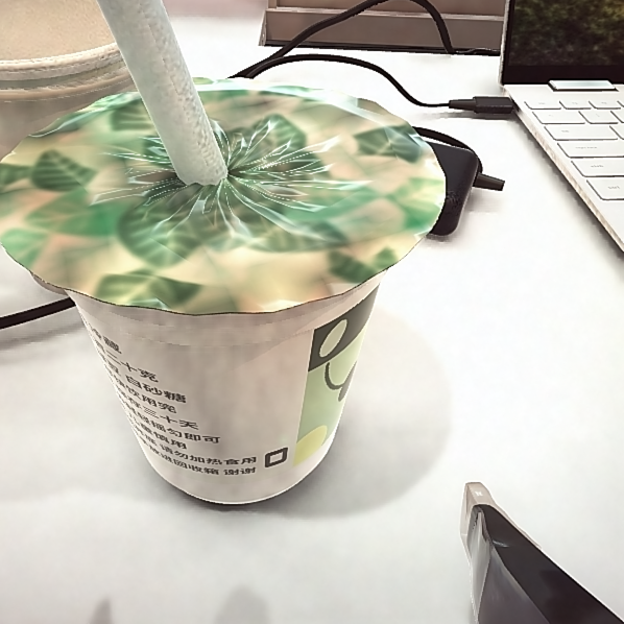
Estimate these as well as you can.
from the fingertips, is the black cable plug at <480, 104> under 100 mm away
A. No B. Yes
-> A
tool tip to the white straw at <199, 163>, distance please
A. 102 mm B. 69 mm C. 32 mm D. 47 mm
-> B
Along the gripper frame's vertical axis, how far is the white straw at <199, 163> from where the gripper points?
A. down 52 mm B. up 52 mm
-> B
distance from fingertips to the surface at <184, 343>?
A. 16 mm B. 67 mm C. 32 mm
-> C
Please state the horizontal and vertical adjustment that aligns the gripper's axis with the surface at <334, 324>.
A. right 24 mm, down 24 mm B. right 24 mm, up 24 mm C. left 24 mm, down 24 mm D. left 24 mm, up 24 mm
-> B
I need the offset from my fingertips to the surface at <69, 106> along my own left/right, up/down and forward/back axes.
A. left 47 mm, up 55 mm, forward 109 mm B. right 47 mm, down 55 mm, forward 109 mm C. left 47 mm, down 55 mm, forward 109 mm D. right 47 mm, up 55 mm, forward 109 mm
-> A
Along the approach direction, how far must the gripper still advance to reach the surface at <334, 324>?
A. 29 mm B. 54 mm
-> A
